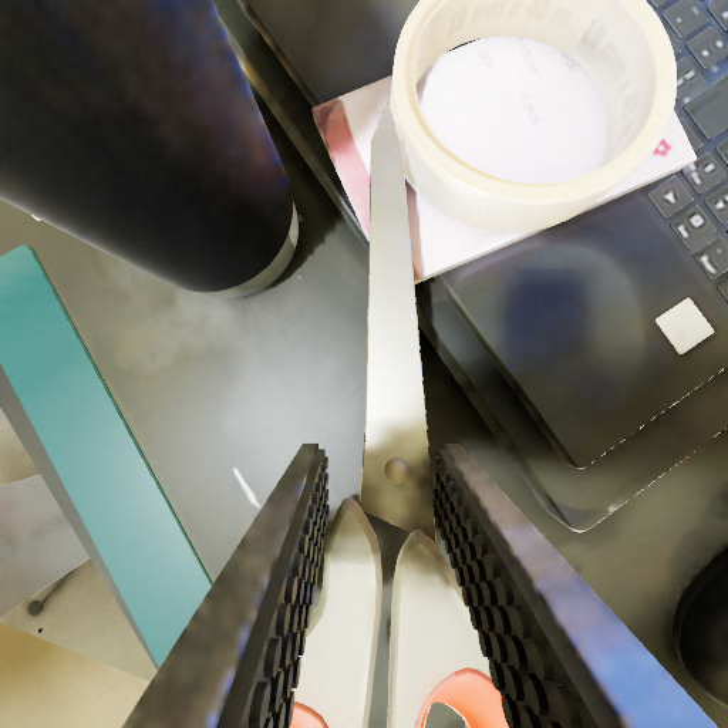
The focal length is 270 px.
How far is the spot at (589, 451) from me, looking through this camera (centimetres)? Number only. 11.4
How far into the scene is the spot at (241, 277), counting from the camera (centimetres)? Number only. 12.2
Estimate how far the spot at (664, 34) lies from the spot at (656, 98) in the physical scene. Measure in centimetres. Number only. 2.4
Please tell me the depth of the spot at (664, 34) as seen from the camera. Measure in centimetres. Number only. 9.5
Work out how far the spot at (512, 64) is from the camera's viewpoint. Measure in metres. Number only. 0.115
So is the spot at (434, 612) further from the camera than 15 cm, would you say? no
